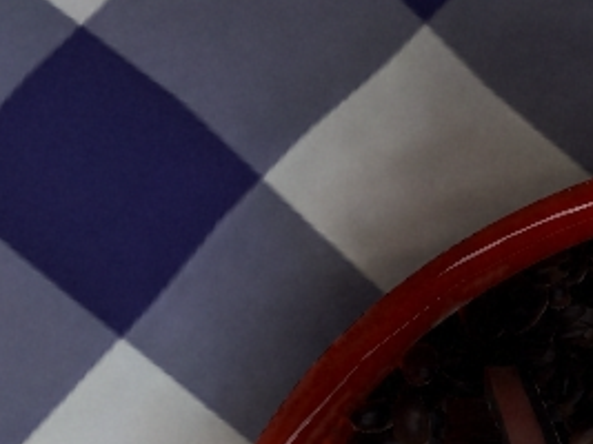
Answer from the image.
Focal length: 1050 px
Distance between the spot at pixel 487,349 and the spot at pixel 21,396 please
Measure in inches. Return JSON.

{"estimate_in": 3.5}

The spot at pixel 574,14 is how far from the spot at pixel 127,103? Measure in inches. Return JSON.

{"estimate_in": 3.1}

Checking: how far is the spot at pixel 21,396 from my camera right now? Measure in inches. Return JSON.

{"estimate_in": 7.9}

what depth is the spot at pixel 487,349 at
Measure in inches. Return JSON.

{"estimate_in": 6.6}

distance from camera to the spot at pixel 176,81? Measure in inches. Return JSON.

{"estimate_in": 7.2}

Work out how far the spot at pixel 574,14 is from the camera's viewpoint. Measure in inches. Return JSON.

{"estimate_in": 6.9}

